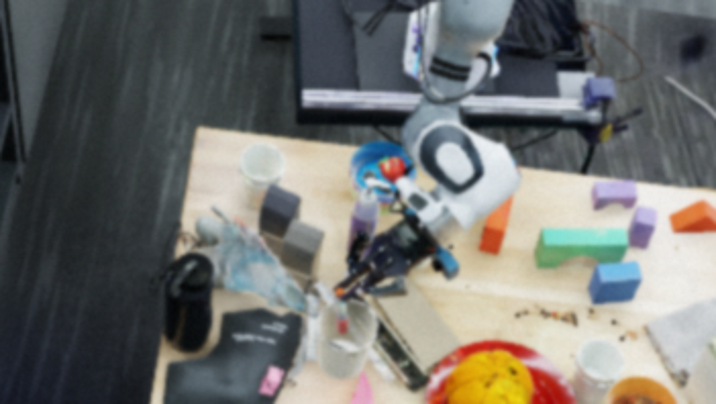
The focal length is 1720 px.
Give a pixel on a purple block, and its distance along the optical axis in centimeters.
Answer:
(643,225), 304.1 centimeters

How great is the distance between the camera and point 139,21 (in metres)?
4.547

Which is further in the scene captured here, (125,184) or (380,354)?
(125,184)

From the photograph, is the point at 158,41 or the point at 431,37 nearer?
the point at 431,37

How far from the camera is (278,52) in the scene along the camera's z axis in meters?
4.533

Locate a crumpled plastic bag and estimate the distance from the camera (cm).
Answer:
(229, 241), 280.6 cm

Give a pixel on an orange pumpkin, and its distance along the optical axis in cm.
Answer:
[480,388], 276.6 cm

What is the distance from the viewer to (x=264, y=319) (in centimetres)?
288.6

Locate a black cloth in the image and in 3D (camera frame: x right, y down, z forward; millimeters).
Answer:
[253,382], at (-170, 295, 2809)

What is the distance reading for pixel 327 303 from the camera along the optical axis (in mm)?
2952

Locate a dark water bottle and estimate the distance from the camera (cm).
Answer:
(194,307), 274.8 cm

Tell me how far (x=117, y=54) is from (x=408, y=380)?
1.888 m

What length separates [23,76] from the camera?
13.319 feet

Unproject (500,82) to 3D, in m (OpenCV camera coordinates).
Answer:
(0.276, -0.231, 3.329)

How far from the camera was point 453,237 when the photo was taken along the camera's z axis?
107.21 inches

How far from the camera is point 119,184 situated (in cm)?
424.7

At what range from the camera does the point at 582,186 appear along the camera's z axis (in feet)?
10.388

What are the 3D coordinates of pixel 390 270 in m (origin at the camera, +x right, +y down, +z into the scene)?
(0.052, 0.109, 2.733)

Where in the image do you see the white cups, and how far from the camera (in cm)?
(258, 166), 304.5 cm

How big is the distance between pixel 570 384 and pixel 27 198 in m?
1.780

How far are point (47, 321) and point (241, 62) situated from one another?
91.4 centimetres

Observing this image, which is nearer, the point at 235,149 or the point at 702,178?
the point at 235,149

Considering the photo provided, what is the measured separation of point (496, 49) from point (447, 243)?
0.649 metres
